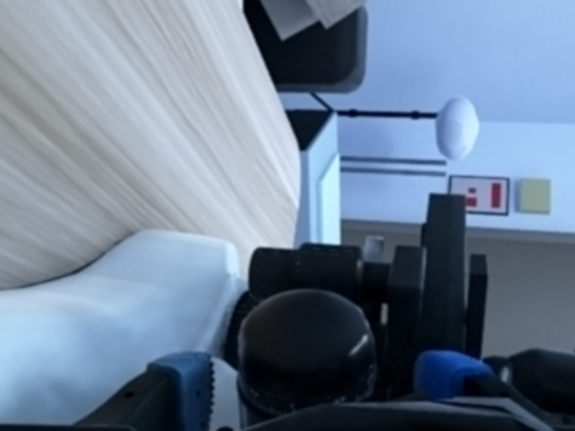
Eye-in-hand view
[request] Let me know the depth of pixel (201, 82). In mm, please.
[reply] The depth is 469 mm.
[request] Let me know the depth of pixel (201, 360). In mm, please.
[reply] The depth is 197 mm.
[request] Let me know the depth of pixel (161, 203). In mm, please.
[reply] The depth is 417 mm.
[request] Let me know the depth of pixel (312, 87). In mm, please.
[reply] The depth is 2012 mm.
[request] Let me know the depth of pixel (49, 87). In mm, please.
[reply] The depth is 295 mm.
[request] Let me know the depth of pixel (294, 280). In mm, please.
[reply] The depth is 245 mm.
